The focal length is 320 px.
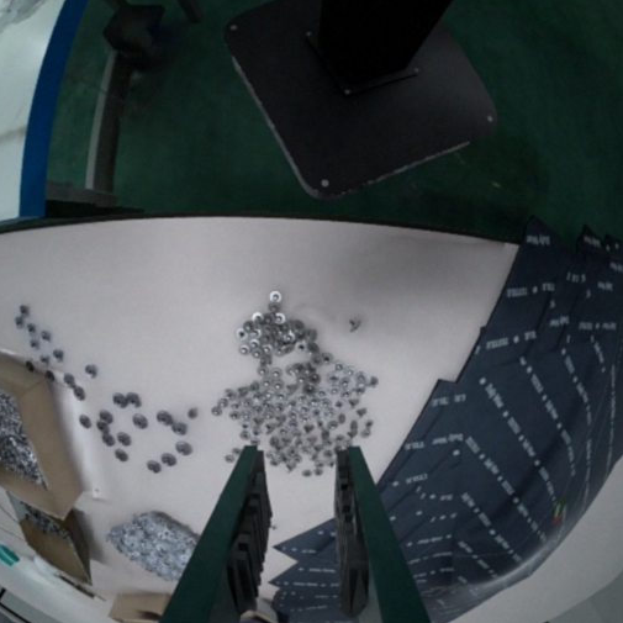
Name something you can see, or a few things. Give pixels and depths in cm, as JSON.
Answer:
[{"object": "brown box", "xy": [67, 482], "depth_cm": 22.1}]

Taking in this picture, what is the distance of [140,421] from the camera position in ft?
0.731

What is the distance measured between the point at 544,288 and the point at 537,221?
0.054 meters

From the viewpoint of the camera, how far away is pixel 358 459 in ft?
0.266

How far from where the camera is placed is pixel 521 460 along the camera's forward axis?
0.761 feet

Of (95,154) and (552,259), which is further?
(95,154)

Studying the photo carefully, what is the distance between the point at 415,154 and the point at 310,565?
2.203 feet

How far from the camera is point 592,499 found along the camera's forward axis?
27.6 centimetres

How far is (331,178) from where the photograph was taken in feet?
1.781

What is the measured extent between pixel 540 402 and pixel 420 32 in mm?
529

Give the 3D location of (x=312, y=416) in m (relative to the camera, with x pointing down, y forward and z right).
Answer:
(0.078, 0.225, 0.001)

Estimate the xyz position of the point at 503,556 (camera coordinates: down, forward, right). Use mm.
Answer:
(269, 226, 212)

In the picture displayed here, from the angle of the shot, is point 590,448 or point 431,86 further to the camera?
point 431,86

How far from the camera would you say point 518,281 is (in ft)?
0.661

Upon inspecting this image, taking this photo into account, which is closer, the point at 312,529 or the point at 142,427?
the point at 142,427

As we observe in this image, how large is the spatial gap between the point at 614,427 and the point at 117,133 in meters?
1.197

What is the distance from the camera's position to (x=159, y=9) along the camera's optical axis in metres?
0.544

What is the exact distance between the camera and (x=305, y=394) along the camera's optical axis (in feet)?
0.699
